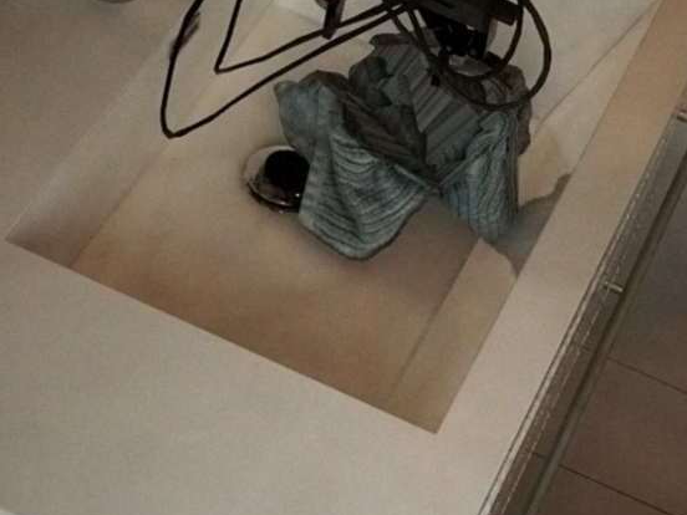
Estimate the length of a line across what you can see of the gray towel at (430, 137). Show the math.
Actual span ≈ 18.7 cm
Edge pixels: (304, 157), (528, 123)
Apparent span = √((528 − 304)² + (157 − 123)²) = 227 px
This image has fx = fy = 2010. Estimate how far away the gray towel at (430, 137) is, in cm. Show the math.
Depth = focal length × actual span ÷ apparent span = 2010 × 18.7 ÷ 227 = 165.6 cm
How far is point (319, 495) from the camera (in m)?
1.31
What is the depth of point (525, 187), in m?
1.66
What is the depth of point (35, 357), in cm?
133.5
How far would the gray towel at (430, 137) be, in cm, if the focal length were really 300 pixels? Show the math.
Depth = focal length × actual span ÷ apparent span = 300 × 18.7 ÷ 227 = 24.7 cm
